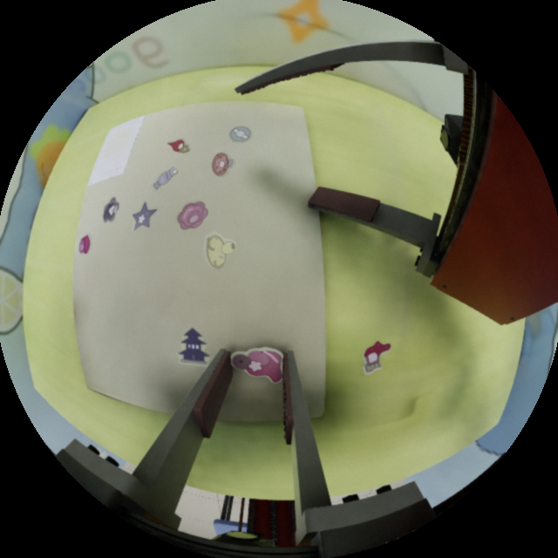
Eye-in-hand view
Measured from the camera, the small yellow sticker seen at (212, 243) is 0.139 m away.
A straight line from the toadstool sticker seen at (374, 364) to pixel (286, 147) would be 0.212 m long.
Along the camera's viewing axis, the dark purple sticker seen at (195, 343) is 0.134 m out.
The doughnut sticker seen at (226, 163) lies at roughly 0.145 m from the camera.
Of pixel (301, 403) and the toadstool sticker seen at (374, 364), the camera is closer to pixel (301, 403).
